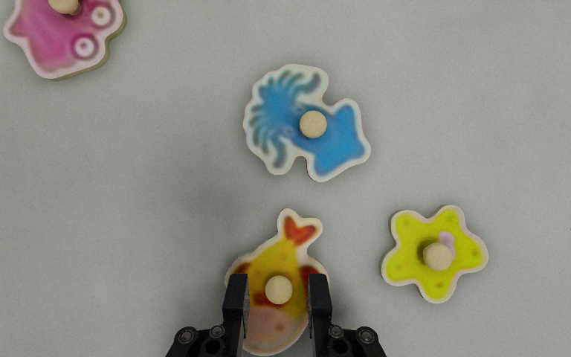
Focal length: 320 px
Now find how far the surface at x=27, y=157 is from the surface at x=415, y=78. (in m)
Answer: Roughly 0.196 m
How far into the scene is the surface at x=334, y=174, counting from the camera? (in m)
Answer: Roughly 0.153 m
If I drew a straight line from the surface at x=99, y=213 to the surface at x=334, y=174, how long would it be? (in m)
Answer: Roughly 0.117 m
Find the distance between the surface at x=528, y=159 and the camera. (in m)
Answer: Roughly 0.158 m
What is the direct line distance between the surface at x=528, y=159 and the surface at x=323, y=251? (in m)
Answer: Roughly 0.112 m
From the camera, how far is the surface at x=99, y=213? (in m)
Answer: Roughly 0.157 m
